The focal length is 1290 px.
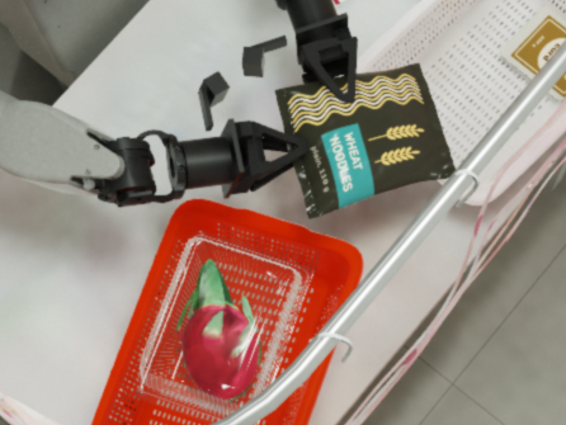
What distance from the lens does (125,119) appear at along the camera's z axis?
182.1 cm

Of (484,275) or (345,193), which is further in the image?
(484,275)

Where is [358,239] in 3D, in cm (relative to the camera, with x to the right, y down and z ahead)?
(10.2, 3.6, 174.8)

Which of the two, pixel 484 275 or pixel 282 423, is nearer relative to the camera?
pixel 282 423

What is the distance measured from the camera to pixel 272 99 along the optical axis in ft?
5.96

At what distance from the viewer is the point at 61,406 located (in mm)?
1703

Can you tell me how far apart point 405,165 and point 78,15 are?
549 mm

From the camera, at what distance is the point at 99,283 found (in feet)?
5.74

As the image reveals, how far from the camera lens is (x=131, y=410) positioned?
1.67 m

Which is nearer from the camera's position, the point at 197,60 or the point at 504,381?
the point at 197,60

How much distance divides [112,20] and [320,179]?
528 mm

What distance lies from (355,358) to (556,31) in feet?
1.75

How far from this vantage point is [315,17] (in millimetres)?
1573

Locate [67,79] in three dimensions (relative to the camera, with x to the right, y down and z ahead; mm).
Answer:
(-327, -203, 1960)

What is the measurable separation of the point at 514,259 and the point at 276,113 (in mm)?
847

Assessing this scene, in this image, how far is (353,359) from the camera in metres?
1.70

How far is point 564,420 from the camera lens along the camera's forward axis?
7.837ft
